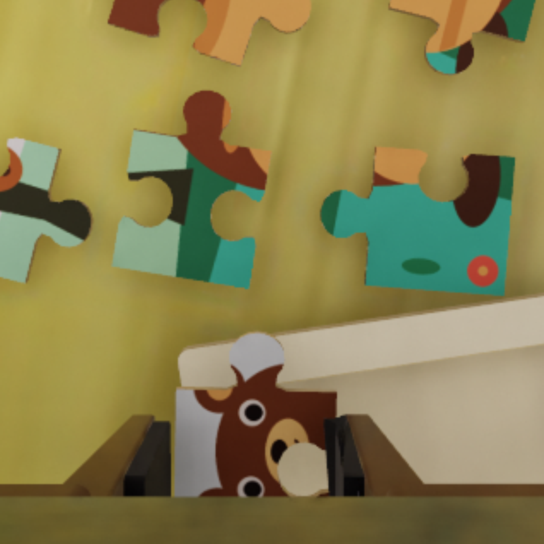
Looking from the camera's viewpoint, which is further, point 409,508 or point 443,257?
point 443,257

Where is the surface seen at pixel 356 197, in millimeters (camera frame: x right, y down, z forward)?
(18, -16, 202)

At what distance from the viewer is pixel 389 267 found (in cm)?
20.3

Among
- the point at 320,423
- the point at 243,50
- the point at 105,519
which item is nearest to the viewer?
the point at 105,519

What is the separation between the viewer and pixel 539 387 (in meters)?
0.204

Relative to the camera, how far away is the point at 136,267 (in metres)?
0.203

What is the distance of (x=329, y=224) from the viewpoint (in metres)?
0.202

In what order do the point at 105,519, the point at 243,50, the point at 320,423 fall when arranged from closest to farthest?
the point at 105,519 → the point at 320,423 → the point at 243,50

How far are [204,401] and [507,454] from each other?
69mm

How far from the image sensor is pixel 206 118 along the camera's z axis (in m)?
0.200

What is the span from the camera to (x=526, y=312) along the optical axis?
0.659 feet

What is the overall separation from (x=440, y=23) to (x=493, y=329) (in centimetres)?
6.4

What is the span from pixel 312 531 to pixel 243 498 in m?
0.012

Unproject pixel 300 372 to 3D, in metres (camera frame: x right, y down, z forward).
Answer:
(0.006, 0.021, 0.202)

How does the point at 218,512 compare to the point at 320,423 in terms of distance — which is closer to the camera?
the point at 218,512

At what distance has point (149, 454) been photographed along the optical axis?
15.1 centimetres

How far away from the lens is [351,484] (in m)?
0.140

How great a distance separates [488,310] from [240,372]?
0.057 meters

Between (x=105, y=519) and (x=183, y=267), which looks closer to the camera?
(x=105, y=519)

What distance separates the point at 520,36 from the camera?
0.653 ft

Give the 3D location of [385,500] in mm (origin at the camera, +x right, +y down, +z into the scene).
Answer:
(11, 23, 98)
